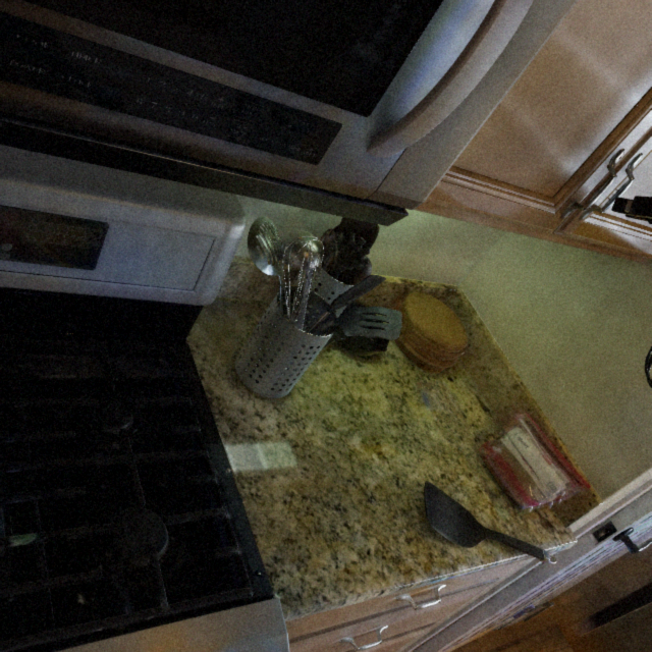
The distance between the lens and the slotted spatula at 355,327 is 1.11 metres.
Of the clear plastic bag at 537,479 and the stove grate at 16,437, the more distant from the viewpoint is the clear plastic bag.
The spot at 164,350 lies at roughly 1.12 metres from the camera.
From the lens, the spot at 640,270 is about 1.31 metres away.
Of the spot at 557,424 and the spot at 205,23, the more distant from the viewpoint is the spot at 557,424.
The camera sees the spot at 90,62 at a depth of 0.47 metres.
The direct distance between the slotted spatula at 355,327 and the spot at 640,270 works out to 0.62 metres.
